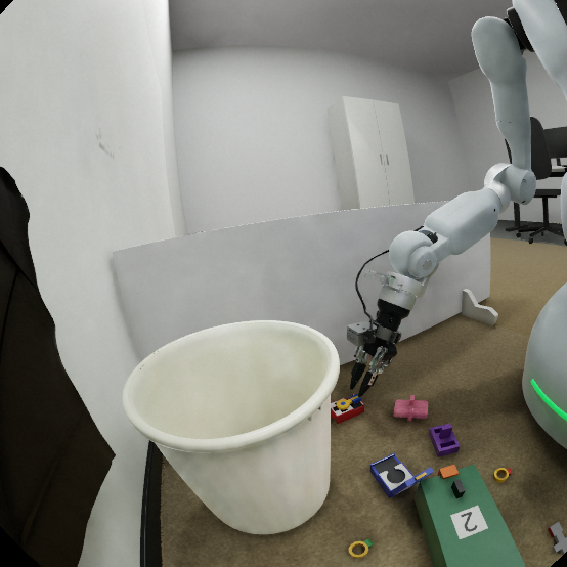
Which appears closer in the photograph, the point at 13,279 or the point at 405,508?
the point at 13,279

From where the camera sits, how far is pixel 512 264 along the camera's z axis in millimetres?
1222

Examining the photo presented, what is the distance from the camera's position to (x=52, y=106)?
0.738 ft

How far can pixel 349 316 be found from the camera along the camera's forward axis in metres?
0.664

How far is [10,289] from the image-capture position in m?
0.116

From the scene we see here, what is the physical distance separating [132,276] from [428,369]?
71.9cm

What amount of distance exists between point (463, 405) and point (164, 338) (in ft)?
2.138

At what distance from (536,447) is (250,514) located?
0.480 m

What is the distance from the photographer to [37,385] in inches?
4.88

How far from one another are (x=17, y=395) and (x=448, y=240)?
24.05 inches

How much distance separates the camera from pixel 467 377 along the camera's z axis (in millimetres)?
516

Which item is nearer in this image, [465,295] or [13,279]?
[13,279]

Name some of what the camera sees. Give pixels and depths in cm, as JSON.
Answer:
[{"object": "pink block", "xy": [412, 406], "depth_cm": 44.5}, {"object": "long green box", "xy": [463, 525], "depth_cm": 17.6}, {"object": "white trash bin", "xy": [247, 448], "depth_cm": 19.9}, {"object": "blue case", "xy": [384, 471], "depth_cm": 33.7}, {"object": "red case", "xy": [351, 411], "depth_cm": 49.6}]

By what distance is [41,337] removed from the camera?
0.144m

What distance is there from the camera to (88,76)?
32.1cm

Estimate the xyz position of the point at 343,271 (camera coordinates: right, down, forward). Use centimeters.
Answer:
(14.3, -2.8, 63.4)

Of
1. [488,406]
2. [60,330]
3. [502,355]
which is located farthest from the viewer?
[502,355]

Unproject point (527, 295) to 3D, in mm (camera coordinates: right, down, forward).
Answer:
(1029, 66, 807)
